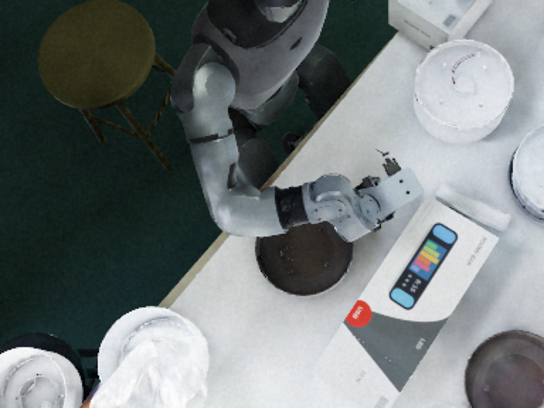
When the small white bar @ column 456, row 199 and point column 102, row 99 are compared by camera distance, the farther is point column 102, row 99.
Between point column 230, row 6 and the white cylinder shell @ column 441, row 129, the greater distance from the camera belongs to the white cylinder shell @ column 441, row 129.
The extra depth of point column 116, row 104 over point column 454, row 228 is 0.65m.
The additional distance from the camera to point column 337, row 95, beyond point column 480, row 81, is 0.23m.
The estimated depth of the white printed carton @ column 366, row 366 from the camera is 1.08m.
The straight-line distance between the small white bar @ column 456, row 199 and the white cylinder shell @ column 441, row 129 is 0.13m.
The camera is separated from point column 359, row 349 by 1.09m.
